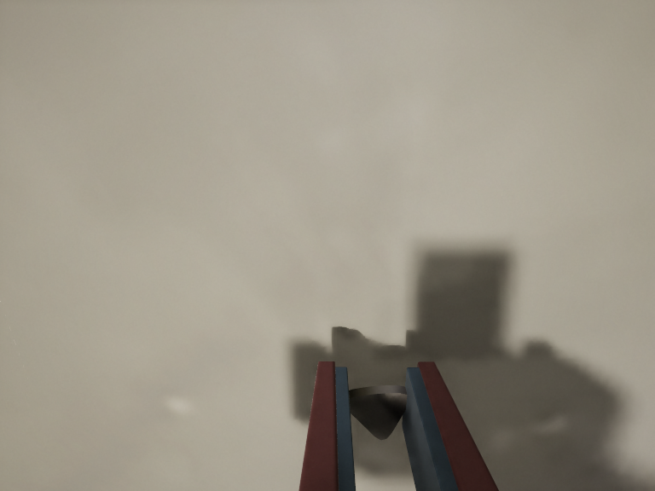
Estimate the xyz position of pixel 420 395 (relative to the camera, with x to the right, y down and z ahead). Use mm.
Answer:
(21, 34, 95)

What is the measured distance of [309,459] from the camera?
0.255 feet

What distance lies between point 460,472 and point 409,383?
0.027 m

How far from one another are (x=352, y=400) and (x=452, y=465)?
0.106ft

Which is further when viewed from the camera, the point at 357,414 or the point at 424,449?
the point at 357,414

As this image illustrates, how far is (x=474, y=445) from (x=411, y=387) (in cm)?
2.1

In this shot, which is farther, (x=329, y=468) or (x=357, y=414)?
(x=357, y=414)

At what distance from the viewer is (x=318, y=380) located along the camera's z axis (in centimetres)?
9.8

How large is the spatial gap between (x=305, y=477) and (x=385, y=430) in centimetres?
4.0

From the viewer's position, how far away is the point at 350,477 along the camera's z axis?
0.246 feet

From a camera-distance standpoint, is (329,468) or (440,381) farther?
(440,381)

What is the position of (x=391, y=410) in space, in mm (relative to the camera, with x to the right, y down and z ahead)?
(16, 42, 106)

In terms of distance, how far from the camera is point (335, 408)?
90mm

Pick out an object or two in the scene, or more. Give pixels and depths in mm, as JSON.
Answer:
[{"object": "dark grey wedge", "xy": [385, 406], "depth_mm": 105}]

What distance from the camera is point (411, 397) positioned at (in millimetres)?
99

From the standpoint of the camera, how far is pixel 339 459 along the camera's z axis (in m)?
0.079

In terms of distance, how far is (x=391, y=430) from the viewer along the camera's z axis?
108mm

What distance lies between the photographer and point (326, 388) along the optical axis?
96 millimetres
